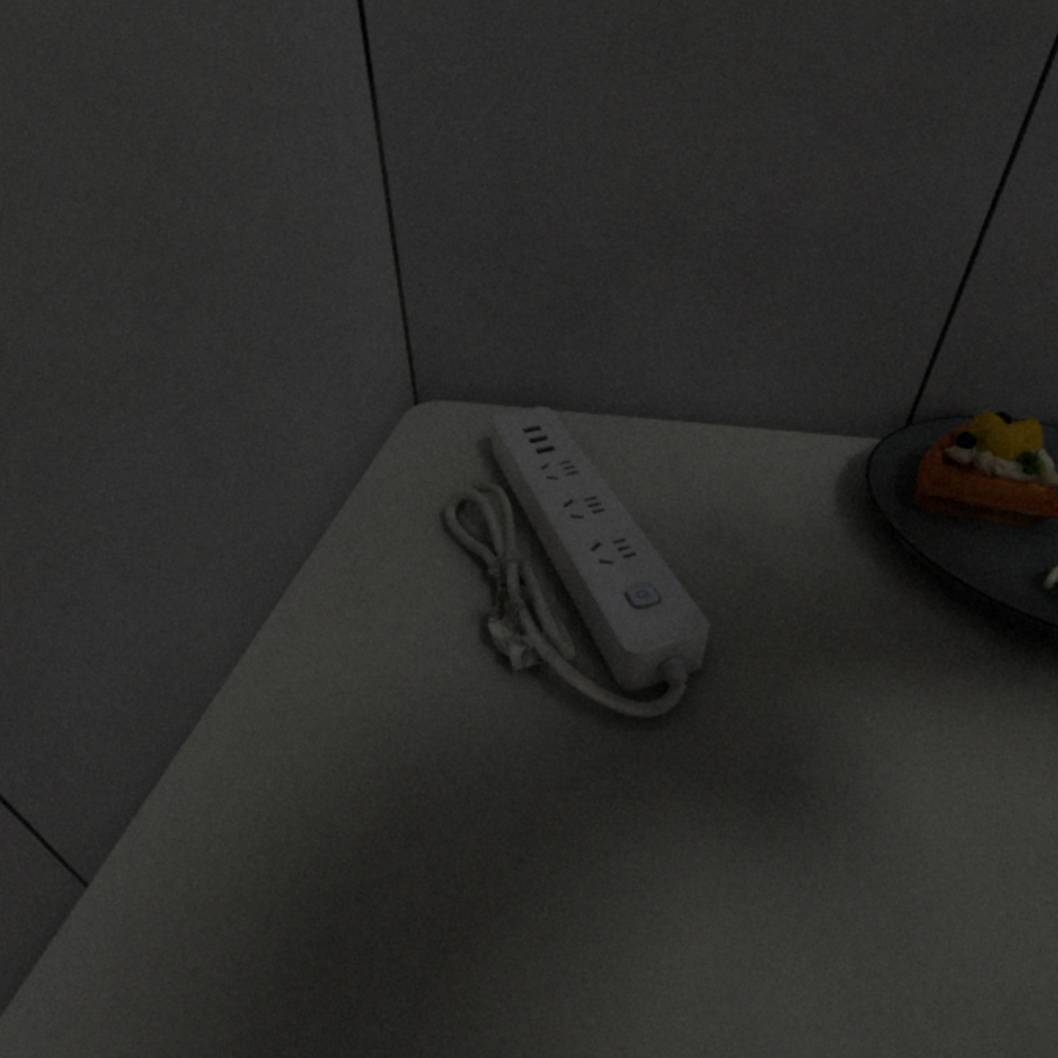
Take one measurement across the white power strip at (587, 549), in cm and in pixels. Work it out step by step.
Physical size ≈ 5.4 cm
Edge pixels: (555, 567), (635, 523)
Apparent size = √((635 − 555)² + (567 − 523)²) = 91 px
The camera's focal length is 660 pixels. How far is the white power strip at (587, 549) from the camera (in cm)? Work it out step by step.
Distance = focal length × physical size / apparent size = 660 × 5.4 / 91 = 39.2 cm
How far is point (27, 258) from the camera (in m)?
0.216
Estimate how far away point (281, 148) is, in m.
0.348
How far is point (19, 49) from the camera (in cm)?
20.6
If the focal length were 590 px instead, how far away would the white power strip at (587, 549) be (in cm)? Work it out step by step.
Distance = focal length × physical size / apparent size = 590 × 5.4 / 91 = 35.0 cm
